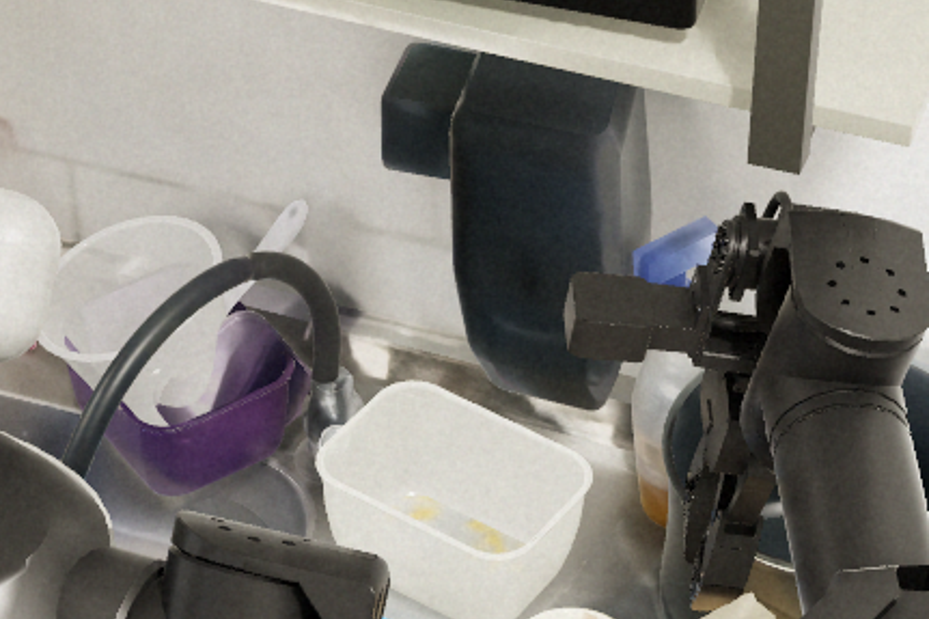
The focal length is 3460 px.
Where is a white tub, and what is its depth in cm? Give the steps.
Position in the image: (466, 501)
Edges: (327, 442), (564, 560)
Apparent size = √((564 − 327)² + (560 − 442)²) = 265 px
Real size ≈ 18.6 cm
Depth = focal length × real size ÷ apparent size = 3460 × 18.6 ÷ 265 = 242.9 cm
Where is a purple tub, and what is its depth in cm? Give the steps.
Position in the image: (184, 456)
Edges: (123, 458), (286, 406)
Apparent size = √((286 − 123)² + (458 − 406)²) = 171 px
Real size ≈ 12.7 cm
Depth = focal length × real size ÷ apparent size = 3460 × 12.7 ÷ 171 = 257.0 cm
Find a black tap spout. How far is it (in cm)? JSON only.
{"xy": [248, 270], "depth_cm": 235.6}
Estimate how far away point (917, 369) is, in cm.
238.7
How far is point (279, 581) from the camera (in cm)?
170.1
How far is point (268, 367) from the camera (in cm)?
253.0
